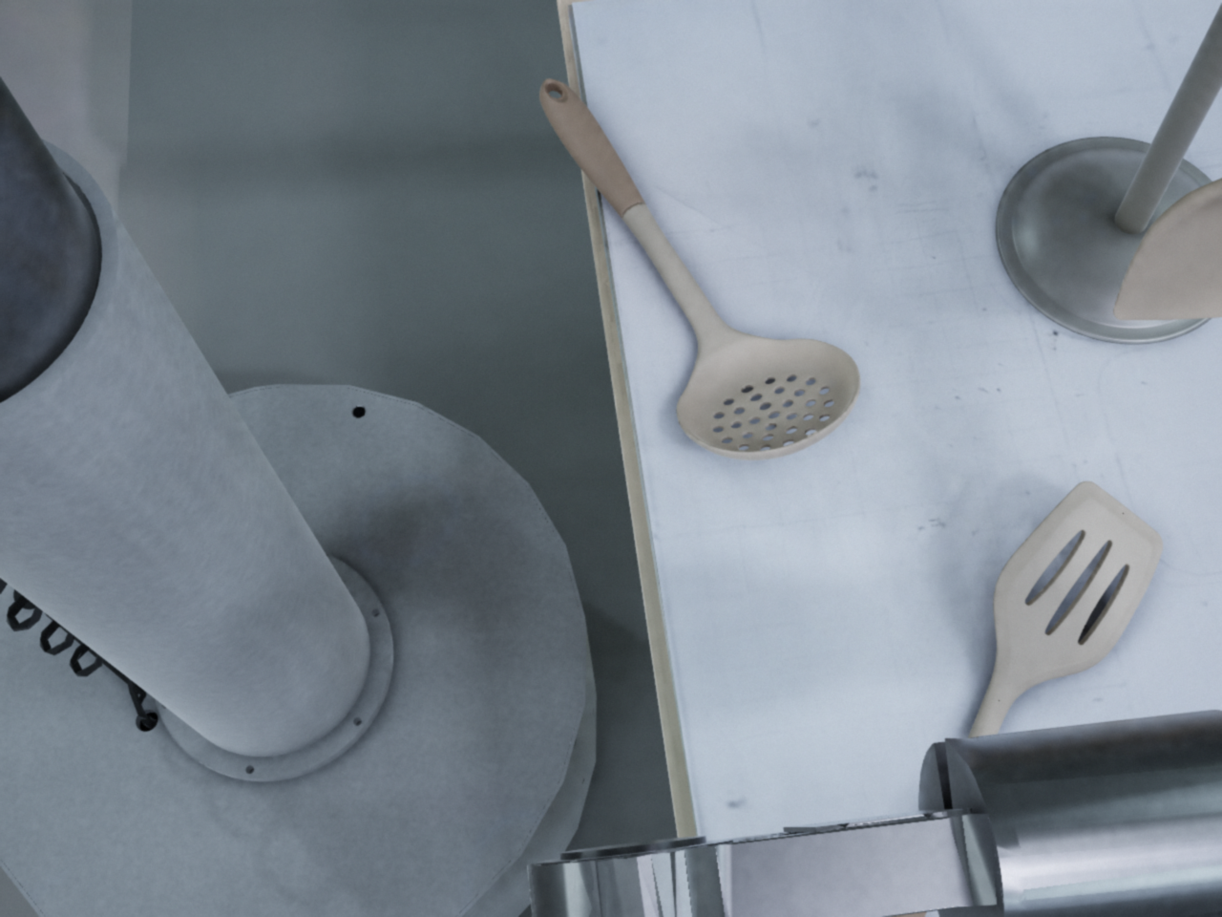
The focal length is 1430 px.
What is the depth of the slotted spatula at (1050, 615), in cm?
77.1
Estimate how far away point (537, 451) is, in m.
1.52
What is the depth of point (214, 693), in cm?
94.5
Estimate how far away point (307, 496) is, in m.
1.22
